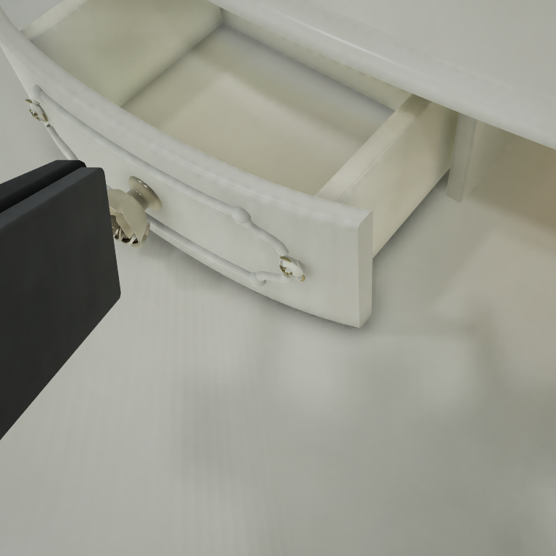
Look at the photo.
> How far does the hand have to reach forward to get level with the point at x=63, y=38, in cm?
Close to 18.3 cm.
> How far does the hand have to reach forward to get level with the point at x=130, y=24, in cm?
Close to 21.2 cm.
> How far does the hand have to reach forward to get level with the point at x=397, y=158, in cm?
Close to 13.7 cm.
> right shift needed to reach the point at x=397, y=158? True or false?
True
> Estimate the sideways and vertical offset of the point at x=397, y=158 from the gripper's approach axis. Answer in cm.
The in-plane displacement from the gripper axis to the point at x=397, y=158 amounts to 1.2 cm right and 2.0 cm down.
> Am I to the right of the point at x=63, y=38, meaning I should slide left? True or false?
True
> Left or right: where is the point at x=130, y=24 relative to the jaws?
Left, no doubt.
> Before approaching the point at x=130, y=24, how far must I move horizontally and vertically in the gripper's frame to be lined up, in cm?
Move the gripper 10.3 cm left and 2.3 cm up.
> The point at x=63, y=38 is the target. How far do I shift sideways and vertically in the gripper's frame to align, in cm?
To line the gripper up with the point at x=63, y=38 in its own frame, it should move 12.2 cm left and 1.8 cm up.
